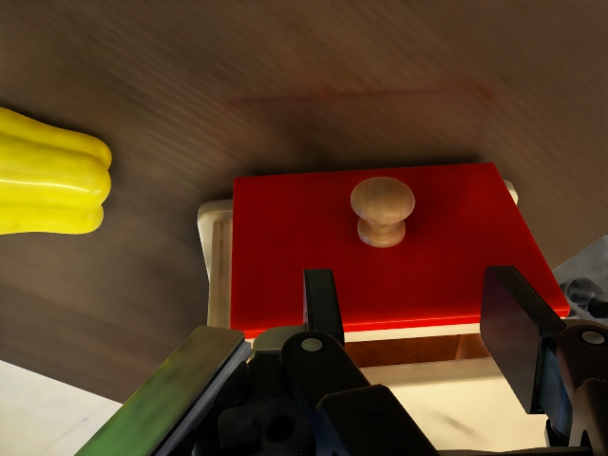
Input: Side offset from my fingertips to the surface at [561, 36]? Measure in centimetres. No need to be exact. Use signs: + is right.
Output: 8
Input: Determine whether the surface at [531, 37] is positioned to the right of the gripper in the frame.
Output: yes
Input: Do I correct left or right to get aligned with the surface at [415, 38]?
Output: right
